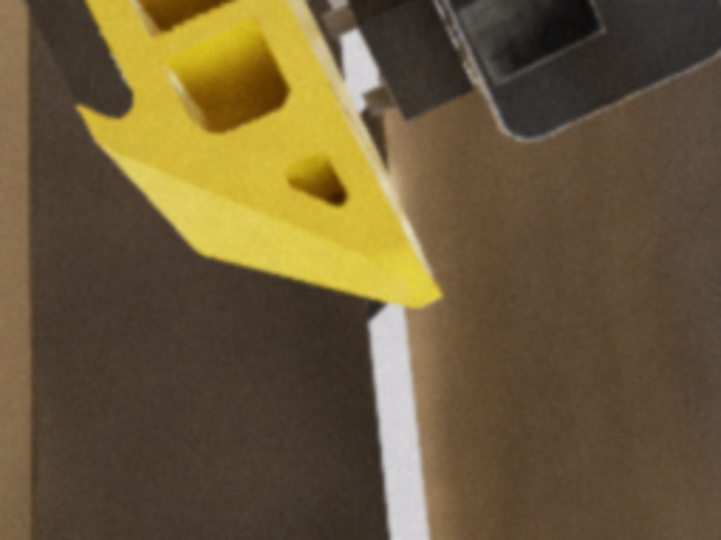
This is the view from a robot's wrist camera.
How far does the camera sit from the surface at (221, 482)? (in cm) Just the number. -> 117.8
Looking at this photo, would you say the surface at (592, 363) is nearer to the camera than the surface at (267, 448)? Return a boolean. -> true
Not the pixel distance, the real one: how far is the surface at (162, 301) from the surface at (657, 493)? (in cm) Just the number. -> 63.3
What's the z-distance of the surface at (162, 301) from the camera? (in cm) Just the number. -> 121.8
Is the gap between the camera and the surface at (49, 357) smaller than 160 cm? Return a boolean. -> true
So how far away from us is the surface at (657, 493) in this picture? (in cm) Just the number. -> 62.3
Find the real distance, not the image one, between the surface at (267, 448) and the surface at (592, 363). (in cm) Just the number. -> 57.3
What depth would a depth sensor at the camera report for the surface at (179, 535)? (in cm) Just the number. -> 114.9
